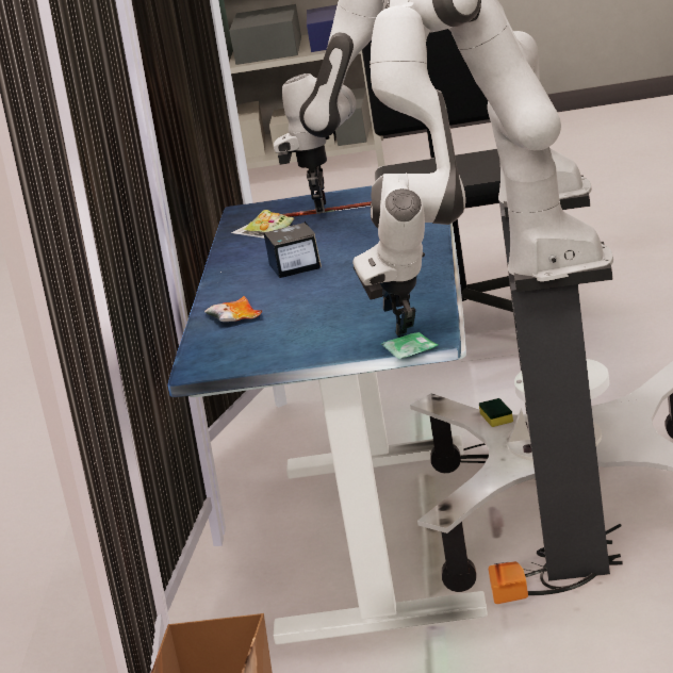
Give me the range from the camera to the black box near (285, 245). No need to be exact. 3.7m
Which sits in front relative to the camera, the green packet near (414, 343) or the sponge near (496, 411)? the green packet
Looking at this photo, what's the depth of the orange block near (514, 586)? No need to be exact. 3.7m
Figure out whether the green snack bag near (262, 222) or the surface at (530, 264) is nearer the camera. the surface at (530, 264)
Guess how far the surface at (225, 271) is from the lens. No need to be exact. 3.9m
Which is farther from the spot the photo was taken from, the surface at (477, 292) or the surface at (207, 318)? the surface at (477, 292)
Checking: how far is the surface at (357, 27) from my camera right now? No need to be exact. 3.9m
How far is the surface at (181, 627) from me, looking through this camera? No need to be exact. 3.2m
